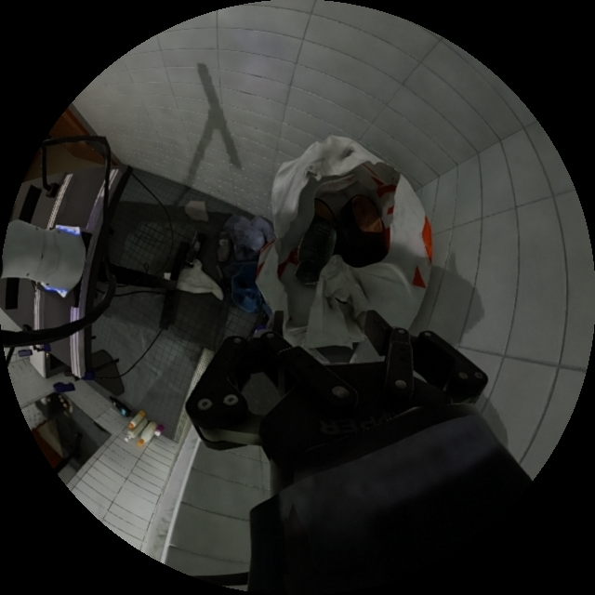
How far does the TCP still need to travel forward to reach the level of the spot at (349,278)?
A: 98 mm
B: 55 mm
A: 98 mm

Tell me whether the jaws would still fall short of the spot at (271,279) once pushed 58 mm along their axis.
A: Yes
B: No
A: Yes

Robot, how far forward along the gripper's pointing direction is the spot at (407,289) from your fingertips?
A: 99 mm
B: 882 mm
C: 425 mm
D: 205 mm
A: 99 mm

Tell me the horizontal and vertical moves to align the end effector with the spot at (349,278).
A: 50 mm left / 9 mm up
B: 50 mm right / 9 mm up
B: 50 mm right / 9 mm up

What's the sideways correction so the jaws line up with the spot at (407,289)?
A: 144 mm right
B: 144 mm left
A: 144 mm right

Determine the left-right offset of the spot at (271,279) from the fingertips.
A: 52 mm left
B: 52 mm right
A: 52 mm left

